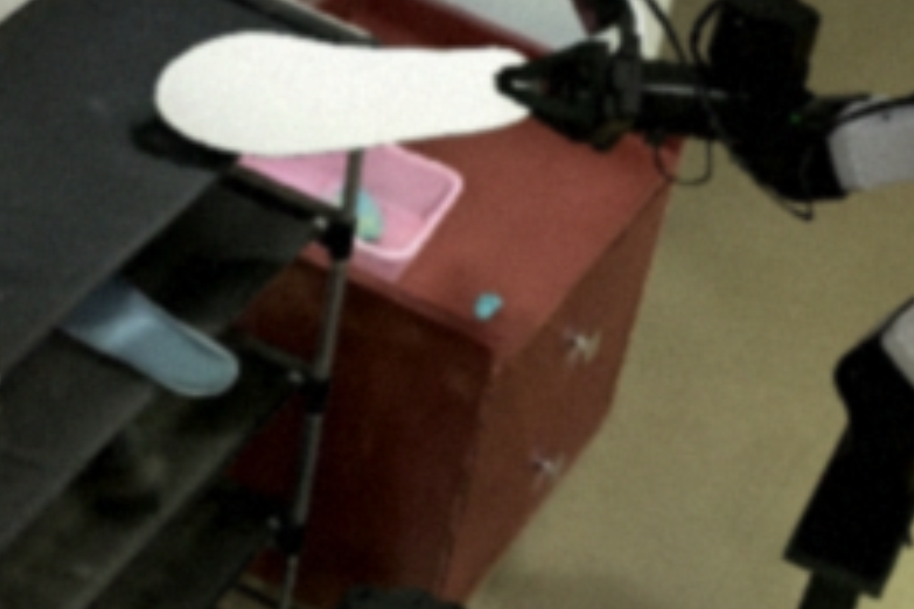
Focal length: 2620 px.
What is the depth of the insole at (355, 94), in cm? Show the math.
Physical span ≈ 25.1 cm
Edges: (154, 94), (497, 94)
Apparent span = 497 − 154 = 343 px
Distance from the camera = focal length × physical span / apparent span = 2620 × 25.1 / 343 = 191.7 cm
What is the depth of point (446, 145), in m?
2.585
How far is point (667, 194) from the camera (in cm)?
266.2
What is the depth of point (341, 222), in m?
2.198
